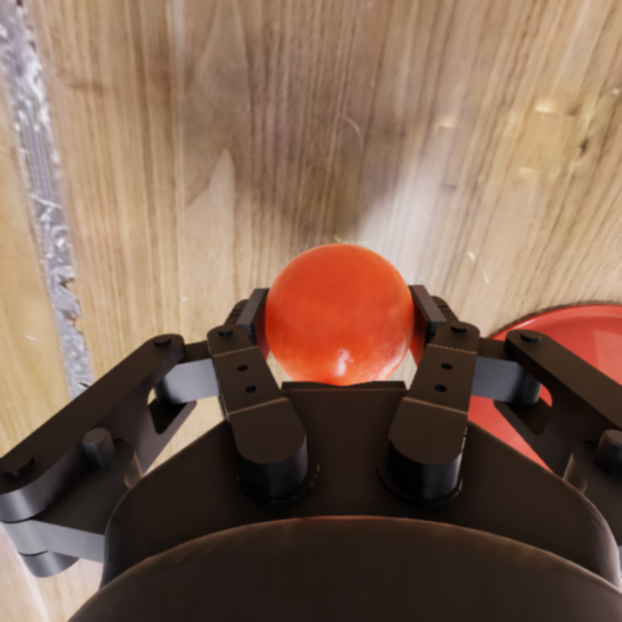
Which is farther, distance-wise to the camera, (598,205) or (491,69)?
(598,205)

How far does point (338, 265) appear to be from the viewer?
4.92 inches

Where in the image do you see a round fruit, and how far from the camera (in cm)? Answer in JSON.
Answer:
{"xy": [360, 296], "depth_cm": 11.8}

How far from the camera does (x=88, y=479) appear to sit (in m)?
0.07

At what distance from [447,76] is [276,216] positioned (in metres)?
0.11

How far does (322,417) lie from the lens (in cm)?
8.0

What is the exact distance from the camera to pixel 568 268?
208mm

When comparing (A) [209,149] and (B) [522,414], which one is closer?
(B) [522,414]

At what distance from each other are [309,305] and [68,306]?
199 mm

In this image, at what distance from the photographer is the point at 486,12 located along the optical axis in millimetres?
158

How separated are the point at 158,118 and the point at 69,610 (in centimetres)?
55.4

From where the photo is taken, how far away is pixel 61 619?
442 mm

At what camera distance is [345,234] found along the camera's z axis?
0.21 m

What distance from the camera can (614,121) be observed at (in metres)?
0.17

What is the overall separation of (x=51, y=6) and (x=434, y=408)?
0.764 feet

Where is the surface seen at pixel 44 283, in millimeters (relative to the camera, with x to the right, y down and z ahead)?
(-170, -18, 232)

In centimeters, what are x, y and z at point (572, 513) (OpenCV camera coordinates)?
(4.1, 3.2, 5.7)
